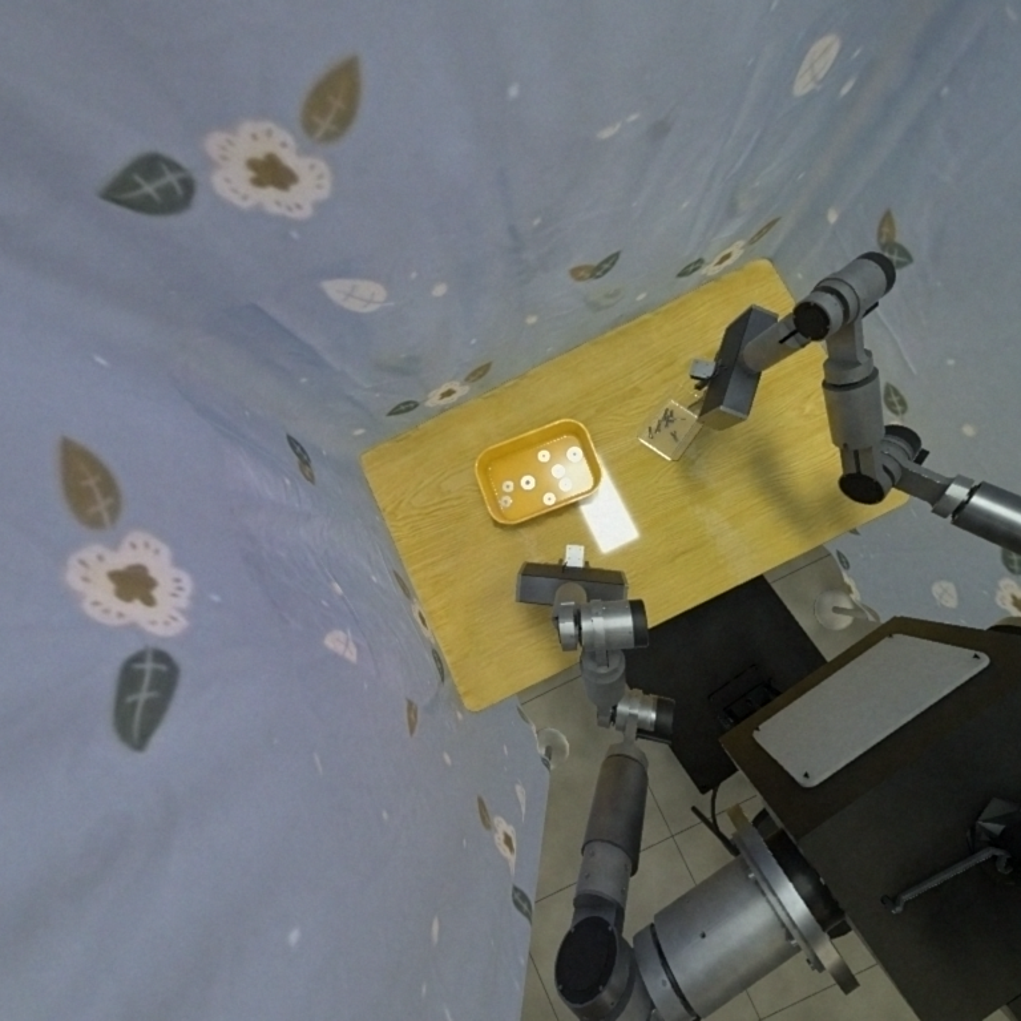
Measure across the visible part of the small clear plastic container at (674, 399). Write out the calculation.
Physical size ≈ 14.4 cm
Edges: (654, 450), (693, 394)
Apparent size = √((693 − 654)² + (450 − 394)²) = 68 px
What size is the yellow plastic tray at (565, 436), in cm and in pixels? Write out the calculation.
Physical size ≈ 24.3 cm
Edges: (482, 493), (595, 450)
Apparent size = √((595 − 482)² + (493 − 450)²) = 121 px
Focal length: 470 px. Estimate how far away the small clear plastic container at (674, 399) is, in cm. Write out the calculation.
Depth = focal length × physical size ÷ apparent size = 470 × 14.4 ÷ 68 = 99.5 cm
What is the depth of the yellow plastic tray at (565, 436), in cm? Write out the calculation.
Depth = focal length × physical size ÷ apparent size = 470 × 24.3 ÷ 121 = 94.4 cm
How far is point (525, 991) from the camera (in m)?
1.551
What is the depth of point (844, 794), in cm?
40.1
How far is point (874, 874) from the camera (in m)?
0.381
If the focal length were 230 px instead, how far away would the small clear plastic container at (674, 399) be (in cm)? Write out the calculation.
Depth = focal length × physical size ÷ apparent size = 230 × 14.4 ÷ 68 = 48.7 cm
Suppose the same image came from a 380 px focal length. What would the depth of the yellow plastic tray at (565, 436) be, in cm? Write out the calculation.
Depth = focal length × physical size ÷ apparent size = 380 × 24.3 ÷ 121 = 76.3 cm
